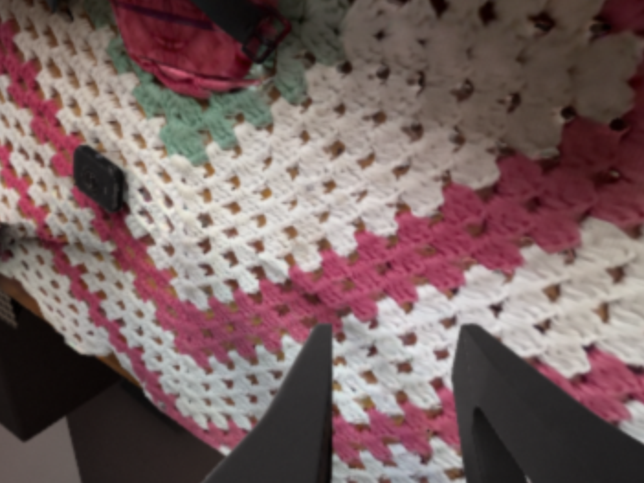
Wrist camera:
Depth order question: does the spot at pixel (74, 208) come after the spot at pixel (98, 21) going away from the camera?
[1] No
[2] Yes

[2] Yes

Depth order question: does the spot at pixel (155, 351) come after the black rounded block at (96, 177) going away from the camera?
[1] No
[2] Yes

[2] Yes

Depth order question: does the spot at pixel (244, 410) come after the spot at pixel (259, 65) going away from the camera?
[1] Yes
[2] No

[1] Yes

Depth order question: does the spot at pixel (259, 186) come after the spot at pixel (386, 219) going away from the camera?
[1] Yes
[2] No

[1] Yes

Compute the norm of the vector from the black rounded block at (96, 177) to the spot at pixel (386, 219).
[1] 15.2 inches
[2] 8.4 inches
[3] 2.5 inches
[4] 4.6 inches

[2] 8.4 inches

